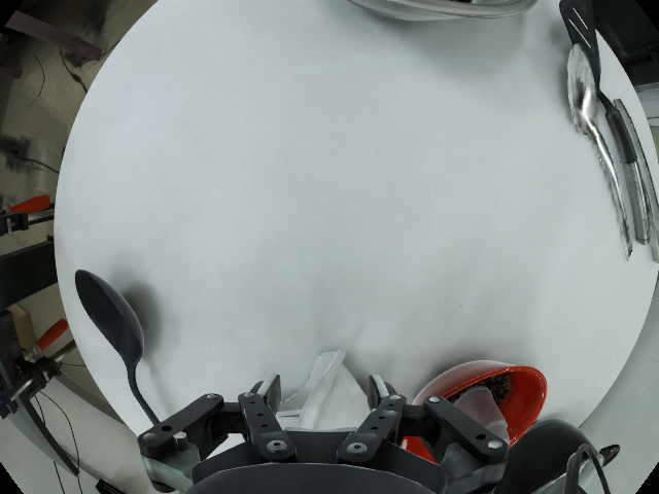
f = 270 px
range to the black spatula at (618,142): 6.4 inches.
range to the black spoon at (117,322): 8.5 inches.
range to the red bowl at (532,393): 7.5 inches.
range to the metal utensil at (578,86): 6.0 inches.
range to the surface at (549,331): 8.8 inches.
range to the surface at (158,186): 7.5 inches.
